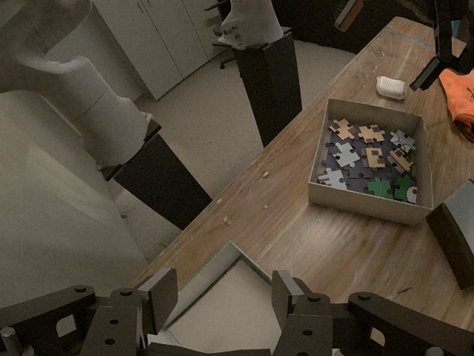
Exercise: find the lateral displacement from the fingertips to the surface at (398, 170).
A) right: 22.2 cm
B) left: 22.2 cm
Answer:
A
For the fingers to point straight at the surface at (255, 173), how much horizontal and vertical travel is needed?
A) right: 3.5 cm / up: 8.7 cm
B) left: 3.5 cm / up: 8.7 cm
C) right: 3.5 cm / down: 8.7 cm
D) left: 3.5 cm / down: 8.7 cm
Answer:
A
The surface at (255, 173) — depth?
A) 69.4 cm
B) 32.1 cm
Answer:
B
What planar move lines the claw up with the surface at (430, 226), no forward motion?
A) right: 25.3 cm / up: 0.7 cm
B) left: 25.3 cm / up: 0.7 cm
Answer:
A
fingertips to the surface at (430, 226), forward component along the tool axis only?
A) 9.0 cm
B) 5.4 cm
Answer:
A
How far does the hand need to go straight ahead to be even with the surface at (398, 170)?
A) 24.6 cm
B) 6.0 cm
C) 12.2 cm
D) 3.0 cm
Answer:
C
